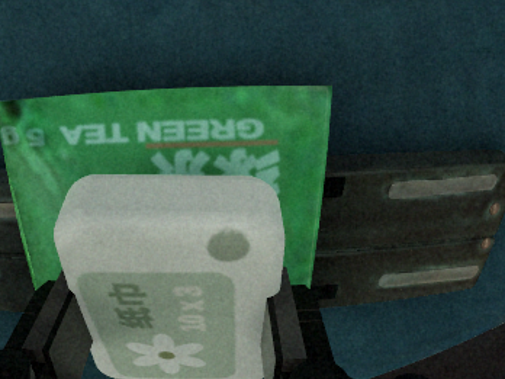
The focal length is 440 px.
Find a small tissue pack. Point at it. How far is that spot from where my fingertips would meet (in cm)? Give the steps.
Where the fingertips would meet: at (174, 302), depth: about 11.8 cm
Small tissue pack: at (125, 241), depth: about 9.1 cm
Forward = object depth - fingertip depth = 9.1 - 11.8 = -2.7 cm
Right of the fingertips: about -0.7 cm
Down from the fingertips: about -2.2 cm
Total distance = sqrt(forward^2 + right^2 + down^2) = sqrt((-2.7)^2 + (-0.7)^2 + (-2.2)^2) = 3.6 cm
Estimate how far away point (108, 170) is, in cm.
12.5
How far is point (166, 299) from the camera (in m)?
0.103
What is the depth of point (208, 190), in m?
0.098
